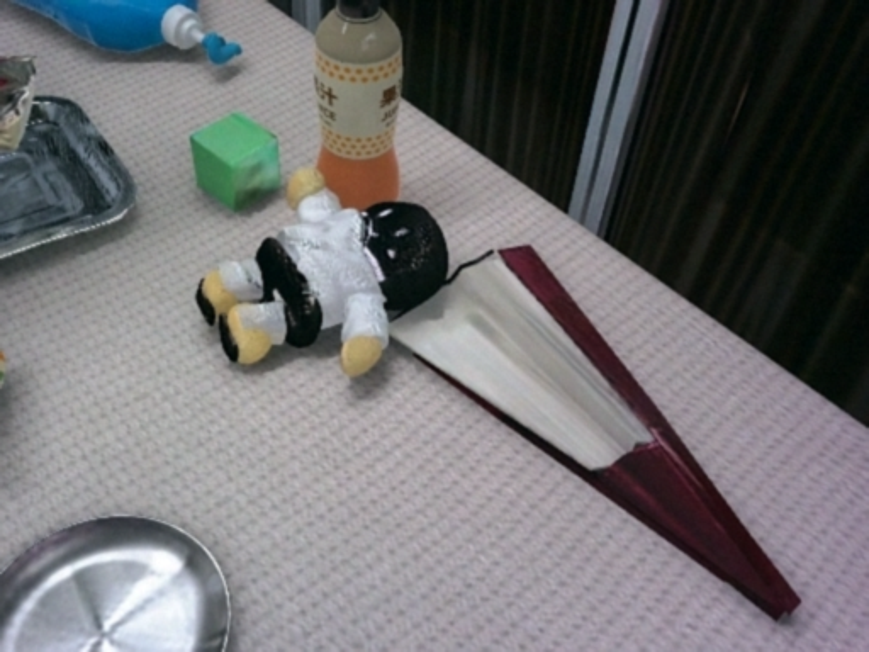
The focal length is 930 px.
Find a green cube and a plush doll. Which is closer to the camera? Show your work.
Green cube: at (245, 175), depth ≈ 73.4 cm
Plush doll: at (328, 284), depth ≈ 63.4 cm
Depths: 63.4 < 73.4
Closer: plush doll
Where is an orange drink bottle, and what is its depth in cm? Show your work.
Location: (358, 51)
Opposite edges: (317, 108), (398, 108)
Size in pixels = 398 − 317 = 81 px
Actual size ≈ 5.9 cm
Depth = focal length × actual size ÷ size in pixels = 930 × 5.9 ÷ 81 = 67.7 cm
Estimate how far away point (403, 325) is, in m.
0.67
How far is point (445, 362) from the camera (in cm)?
65.0
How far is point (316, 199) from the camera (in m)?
0.68
